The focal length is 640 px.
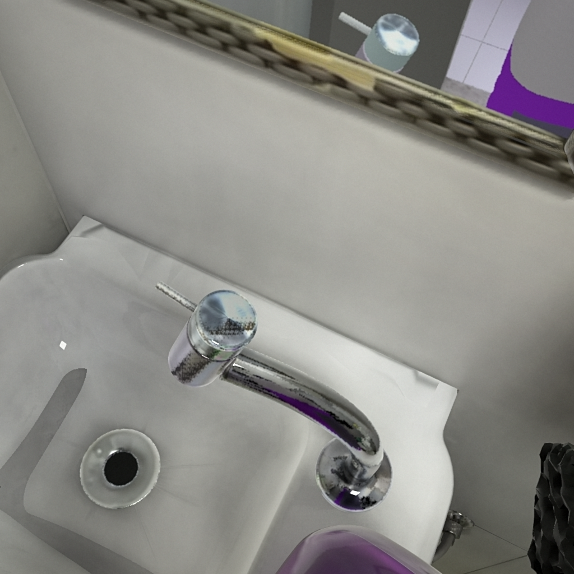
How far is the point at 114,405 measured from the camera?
0.598m

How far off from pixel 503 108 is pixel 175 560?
44.3cm

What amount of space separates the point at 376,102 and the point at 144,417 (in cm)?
40.1

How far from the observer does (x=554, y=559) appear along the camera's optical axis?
91 mm

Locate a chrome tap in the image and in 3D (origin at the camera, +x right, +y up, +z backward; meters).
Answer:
(228,318), at (-0.028, -0.015, -0.303)

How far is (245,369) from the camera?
34.1cm

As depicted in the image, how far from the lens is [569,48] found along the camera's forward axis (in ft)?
0.796

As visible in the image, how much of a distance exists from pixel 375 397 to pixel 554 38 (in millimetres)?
330

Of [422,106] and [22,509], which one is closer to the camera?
[422,106]

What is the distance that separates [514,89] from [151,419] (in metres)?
0.445

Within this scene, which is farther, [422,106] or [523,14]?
[422,106]

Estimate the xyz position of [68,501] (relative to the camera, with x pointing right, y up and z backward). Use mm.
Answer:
(-191, -187, -557)

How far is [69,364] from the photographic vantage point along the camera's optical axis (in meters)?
0.607

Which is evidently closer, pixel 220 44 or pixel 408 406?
pixel 220 44

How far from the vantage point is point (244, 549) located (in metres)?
0.508

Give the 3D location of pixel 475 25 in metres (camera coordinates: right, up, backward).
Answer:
(0.075, 0.103, -0.252)

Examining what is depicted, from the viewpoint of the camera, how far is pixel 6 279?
0.550 metres

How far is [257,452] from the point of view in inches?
22.48
